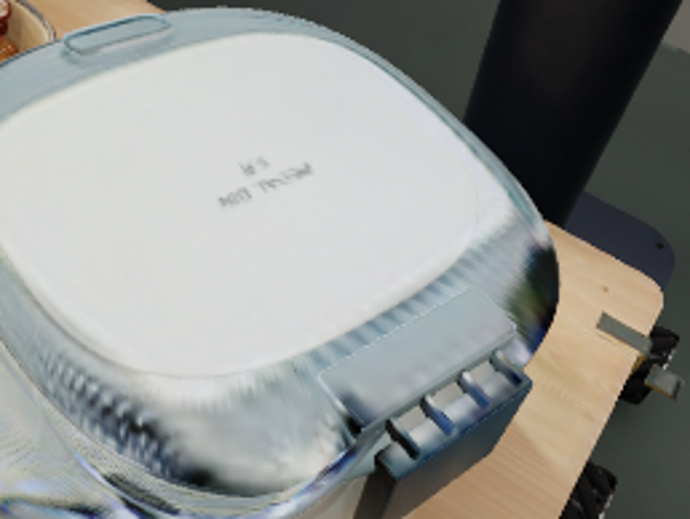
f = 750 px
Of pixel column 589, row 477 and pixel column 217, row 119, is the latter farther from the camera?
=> nope
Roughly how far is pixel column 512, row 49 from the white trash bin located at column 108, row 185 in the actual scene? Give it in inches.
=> 21.1in
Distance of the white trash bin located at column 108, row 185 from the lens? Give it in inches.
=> 10.0in
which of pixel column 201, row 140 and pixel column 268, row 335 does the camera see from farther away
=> pixel column 201, row 140
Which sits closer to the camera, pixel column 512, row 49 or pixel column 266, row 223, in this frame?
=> pixel column 266, row 223
